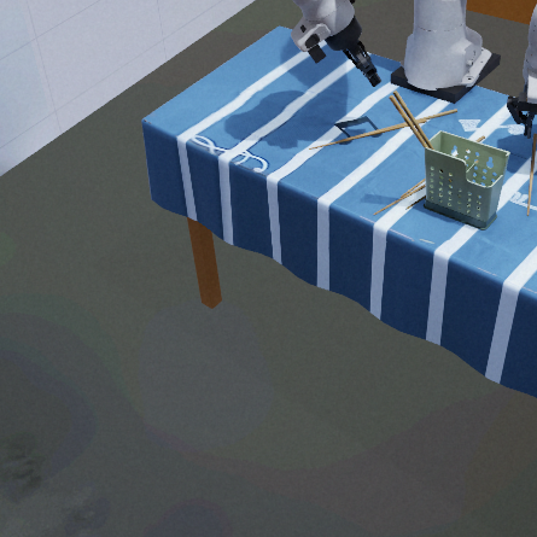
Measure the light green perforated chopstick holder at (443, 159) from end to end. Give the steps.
Actual size ≈ 14.5 cm
Edges: (425, 164), (501, 188)
Size in the image = √((501 - 425)² + (188 - 164)²) = 80 px
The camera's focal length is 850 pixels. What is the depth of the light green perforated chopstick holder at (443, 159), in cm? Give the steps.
Depth = focal length · actual size / size in the image = 850 · 14.5 / 80 = 154.1 cm
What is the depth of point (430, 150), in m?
1.573
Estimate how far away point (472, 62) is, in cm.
194.8
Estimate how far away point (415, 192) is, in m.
1.714
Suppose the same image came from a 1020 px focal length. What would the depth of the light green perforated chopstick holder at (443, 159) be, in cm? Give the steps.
Depth = focal length · actual size / size in the image = 1020 · 14.5 / 80 = 184.9 cm
